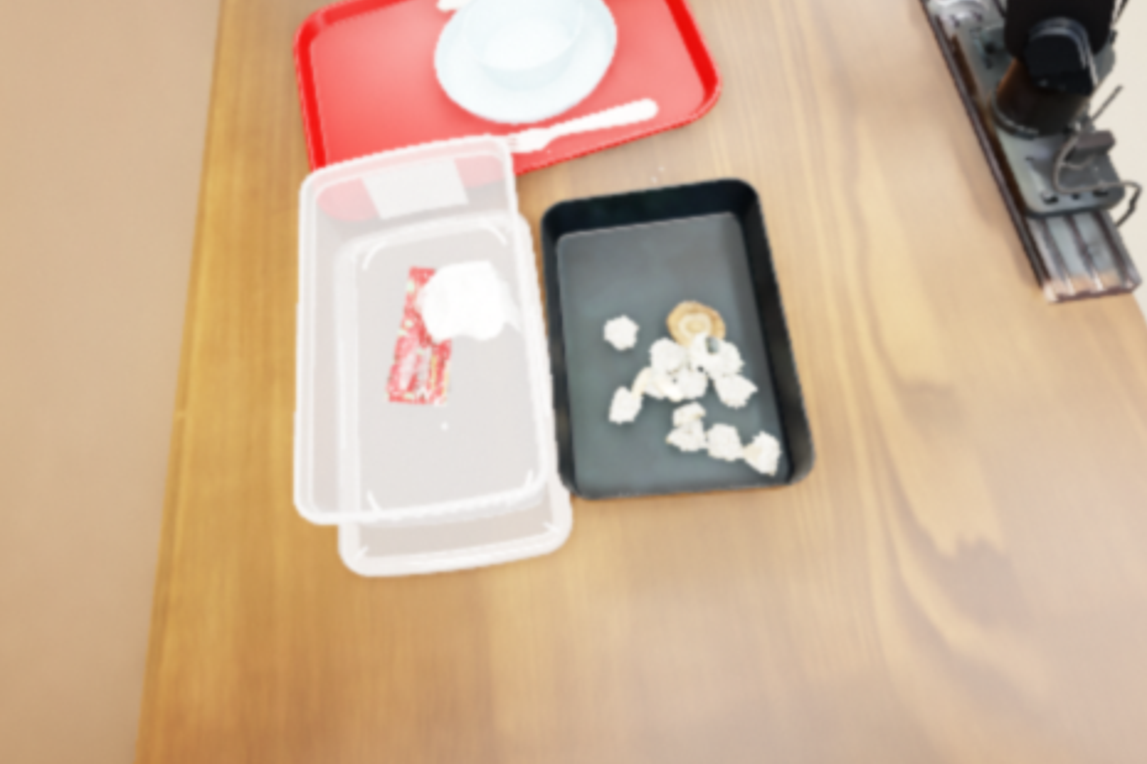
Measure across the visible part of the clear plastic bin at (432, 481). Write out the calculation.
Physical span: about 18.7 cm
Edge pixels: (296, 349), (532, 320)
Apparent span = sqrt((532 - 296)^2 + (349 - 320)^2) = 238 px
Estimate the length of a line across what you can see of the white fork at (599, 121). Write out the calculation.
Physical span: about 13.6 cm
Edge pixels: (518, 142), (655, 108)
Apparent span = sqrt((655 - 518)^2 + (142 - 108)^2) = 141 px
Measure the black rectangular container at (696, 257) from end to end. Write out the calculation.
Physical span: about 26.7 cm
Edge pixels: (661, 185), (689, 495)
Apparent span = sqrt((689 - 661)^2 + (495 - 185)^2) = 311 px
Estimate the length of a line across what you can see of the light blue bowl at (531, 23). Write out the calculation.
Physical span: about 11.7 cm
Edge pixels: (464, 34), (579, 34)
Apparent span = 579 - 464 = 115 px
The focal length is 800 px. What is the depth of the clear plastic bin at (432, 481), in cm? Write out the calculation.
Distance = focal length * physical span / apparent span = 800 * 18.7 / 238 = 62.9 cm
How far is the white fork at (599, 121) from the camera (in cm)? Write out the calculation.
Distance = focal length * physical span / apparent span = 800 * 13.6 / 141 = 77.2 cm
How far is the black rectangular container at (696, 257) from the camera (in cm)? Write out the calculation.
Distance = focal length * physical span / apparent span = 800 * 26.7 / 311 = 68.7 cm
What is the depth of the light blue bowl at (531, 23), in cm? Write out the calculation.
Distance = focal length * physical span / apparent span = 800 * 11.7 / 115 = 81.4 cm
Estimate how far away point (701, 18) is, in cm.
81.4
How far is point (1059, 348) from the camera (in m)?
0.612
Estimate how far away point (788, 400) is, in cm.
61.6
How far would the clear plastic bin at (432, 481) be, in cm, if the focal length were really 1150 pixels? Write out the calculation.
Distance = focal length * physical span / apparent span = 1150 * 18.7 / 238 = 90.4 cm
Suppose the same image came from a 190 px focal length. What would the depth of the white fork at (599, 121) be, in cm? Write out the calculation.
Distance = focal length * physical span / apparent span = 190 * 13.6 / 141 = 18.3 cm
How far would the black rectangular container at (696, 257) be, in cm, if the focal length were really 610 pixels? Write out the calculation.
Distance = focal length * physical span / apparent span = 610 * 26.7 / 311 = 52.4 cm
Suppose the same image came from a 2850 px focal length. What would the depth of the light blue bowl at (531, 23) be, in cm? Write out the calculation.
Distance = focal length * physical span / apparent span = 2850 * 11.7 / 115 = 290.0 cm
